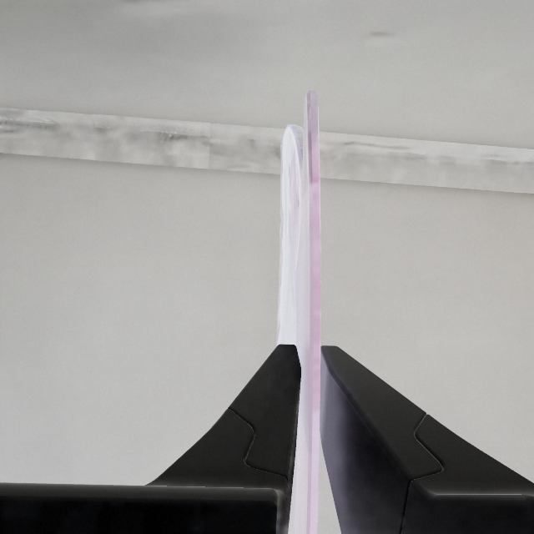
The lateral and vertical move bringing the gripper in line with the long pale grey strip at <367, 157> is 0.060 meters right and 0.016 meters up.
Along the gripper's pointing direction, the long pale grey strip at <367, 157> lies ahead of the fingertips by 0.228 meters.
